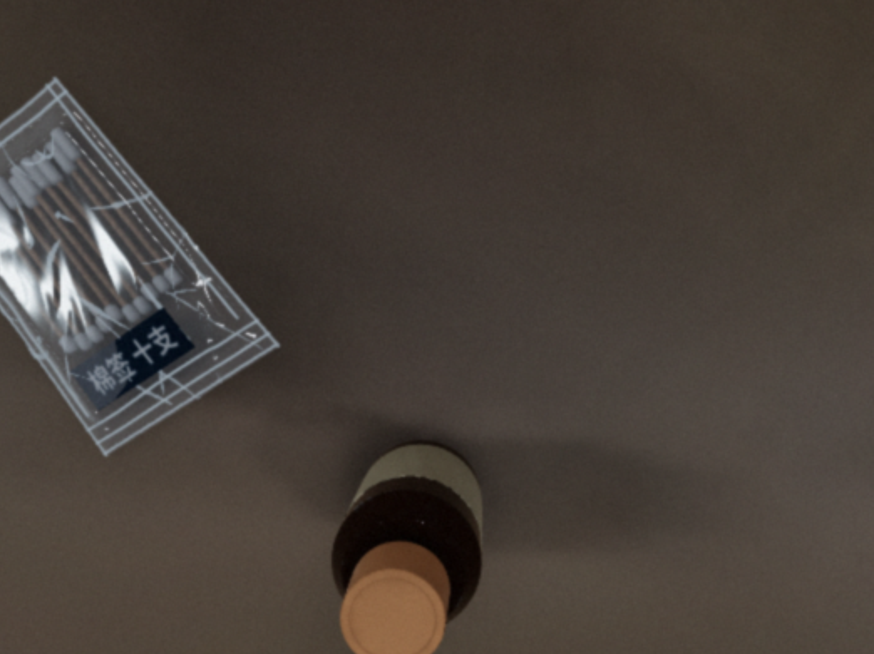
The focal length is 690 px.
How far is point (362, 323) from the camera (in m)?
0.251
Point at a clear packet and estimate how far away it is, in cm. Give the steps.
Position in the image: (46, 231)
Opposite edges: (18, 334), (168, 210)
Apparent span = sqrt((168 - 18)^2 + (334 - 210)^2) = 195 px
Actual span ≈ 7.2 cm
Depth = focal length * actual span / apparent span = 690 * 7.2 / 195 = 25.5 cm
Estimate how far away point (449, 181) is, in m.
0.244
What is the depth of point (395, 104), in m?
0.241
